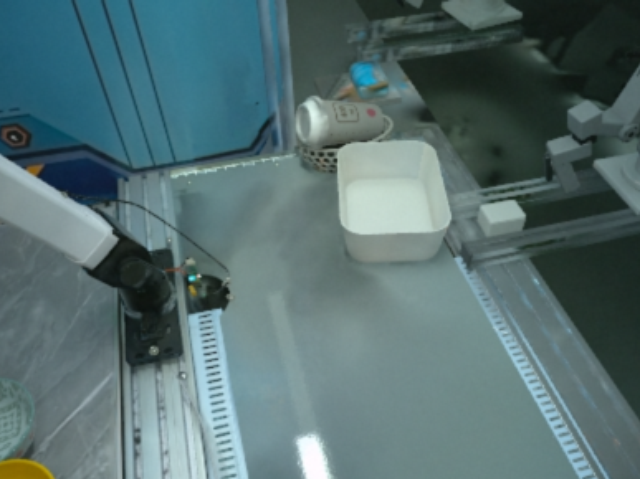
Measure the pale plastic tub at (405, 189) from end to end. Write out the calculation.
Real size ≈ 16.2 cm
Endpoints: (339, 203), (446, 198)
Size in pixels = √((446 - 339)² + (203 - 198)²) = 107 px
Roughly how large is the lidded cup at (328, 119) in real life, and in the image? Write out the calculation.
Real size ≈ 14.2 cm
Endpoints: (296, 126), (380, 110)
Size in pixels = √((380 - 296)² + (126 - 110)²) = 86 px
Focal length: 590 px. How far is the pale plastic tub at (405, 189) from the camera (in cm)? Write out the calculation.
Depth = focal length × real size / size in pixels = 590 × 16.2 / 107 = 89.3 cm
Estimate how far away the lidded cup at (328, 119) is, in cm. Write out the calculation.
Depth = focal length × real size / size in pixels = 590 × 14.2 / 86 = 97.4 cm
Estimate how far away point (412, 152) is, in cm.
97.0
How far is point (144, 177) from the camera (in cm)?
103.1
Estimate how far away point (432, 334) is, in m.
0.787
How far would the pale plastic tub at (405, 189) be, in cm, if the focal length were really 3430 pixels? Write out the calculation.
Depth = focal length × real size / size in pixels = 3430 × 16.2 / 107 = 519.3 cm
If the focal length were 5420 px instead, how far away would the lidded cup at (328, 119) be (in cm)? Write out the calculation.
Depth = focal length × real size / size in pixels = 5420 × 14.2 / 86 = 894.9 cm
